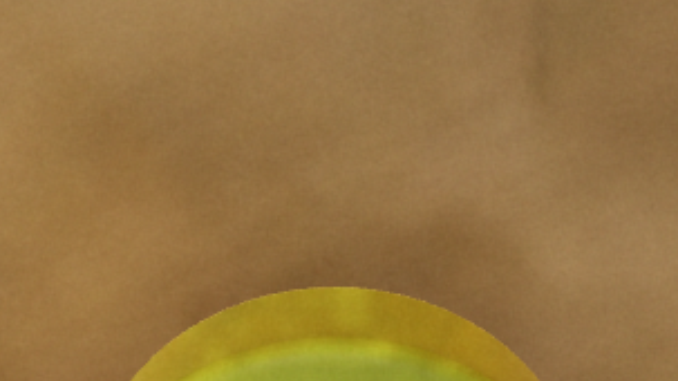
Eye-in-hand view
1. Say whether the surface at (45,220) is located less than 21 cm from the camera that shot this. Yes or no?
Yes
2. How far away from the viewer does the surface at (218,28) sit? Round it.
Approx. 13 cm
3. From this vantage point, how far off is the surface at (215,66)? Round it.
Approx. 13 cm
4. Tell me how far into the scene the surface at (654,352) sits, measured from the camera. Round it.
Approx. 14 cm
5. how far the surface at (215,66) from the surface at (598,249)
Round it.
Approx. 4 cm
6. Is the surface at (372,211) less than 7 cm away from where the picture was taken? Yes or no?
No
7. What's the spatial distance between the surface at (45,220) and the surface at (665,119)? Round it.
Approx. 6 cm
